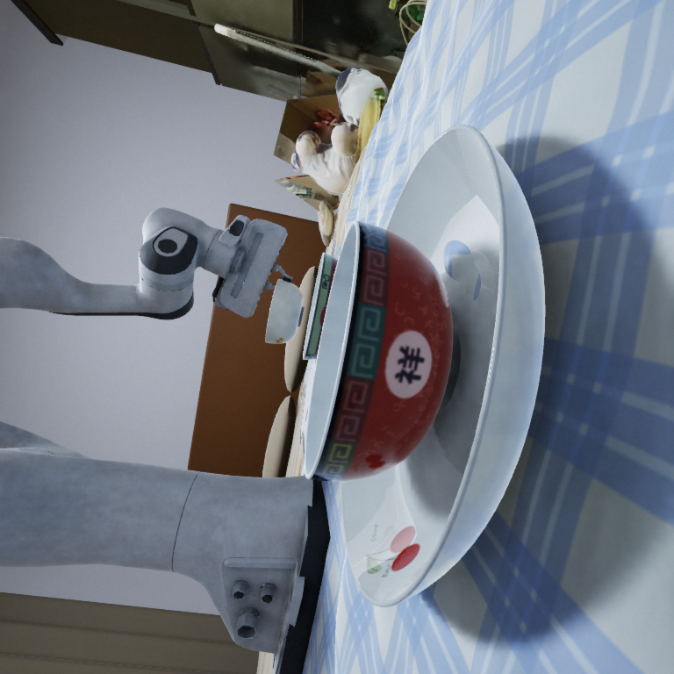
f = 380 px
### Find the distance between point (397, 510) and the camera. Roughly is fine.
19 centimetres

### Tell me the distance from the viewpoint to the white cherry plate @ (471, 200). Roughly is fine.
16 centimetres

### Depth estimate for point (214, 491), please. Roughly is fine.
44 centimetres

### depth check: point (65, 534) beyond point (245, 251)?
No

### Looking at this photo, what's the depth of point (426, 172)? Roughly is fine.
18 centimetres

